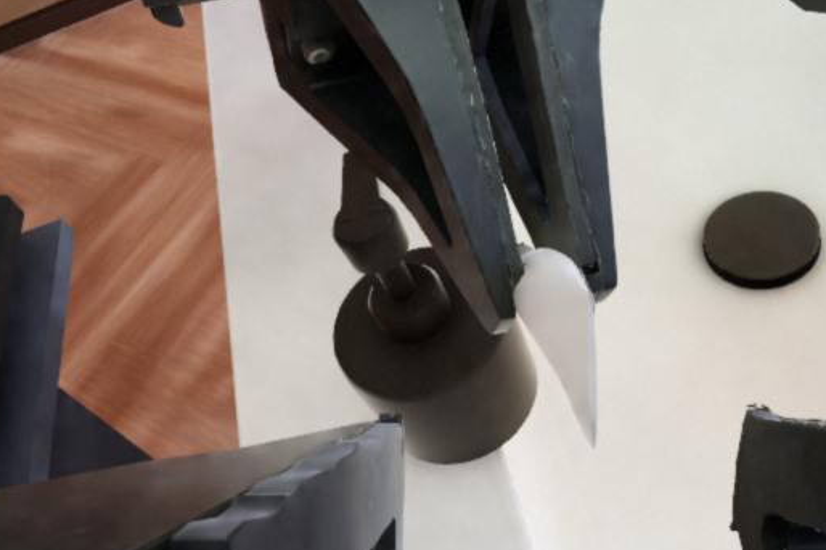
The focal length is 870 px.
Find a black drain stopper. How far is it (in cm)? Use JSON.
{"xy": [791, 227], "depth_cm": 50.7}
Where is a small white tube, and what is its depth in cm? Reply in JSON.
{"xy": [563, 328], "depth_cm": 10.3}
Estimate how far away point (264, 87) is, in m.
0.521
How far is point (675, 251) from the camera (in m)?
0.537
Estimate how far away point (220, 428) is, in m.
1.395
